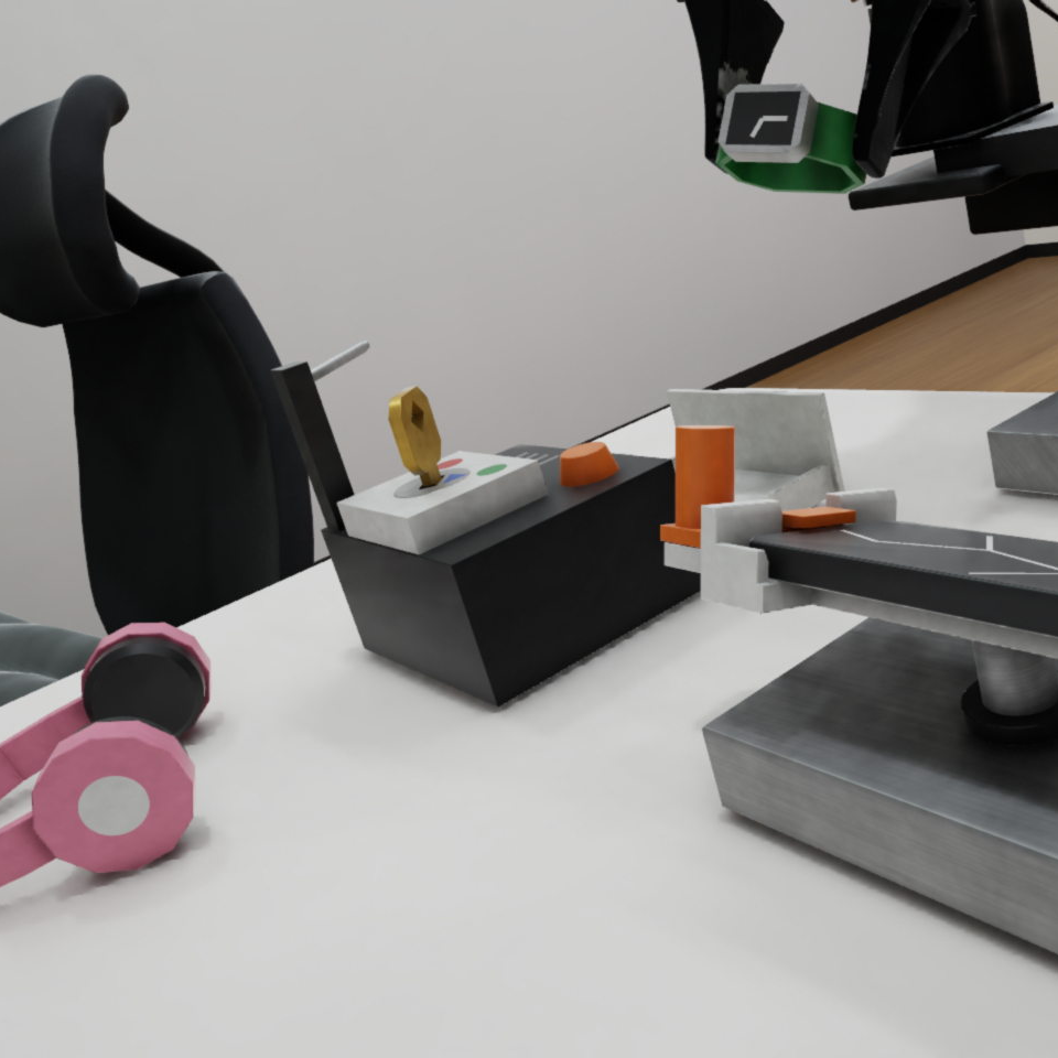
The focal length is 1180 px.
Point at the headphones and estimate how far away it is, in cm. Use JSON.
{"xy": [114, 767], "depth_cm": 35.8}
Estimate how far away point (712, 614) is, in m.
0.445
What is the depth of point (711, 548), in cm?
29.3
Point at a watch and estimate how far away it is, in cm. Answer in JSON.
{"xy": [767, 117], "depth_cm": 43.4}
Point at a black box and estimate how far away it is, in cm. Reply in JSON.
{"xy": [483, 542], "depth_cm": 40.8}
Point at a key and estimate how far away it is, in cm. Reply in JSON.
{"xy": [422, 440], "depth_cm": 43.8}
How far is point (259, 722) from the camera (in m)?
0.455
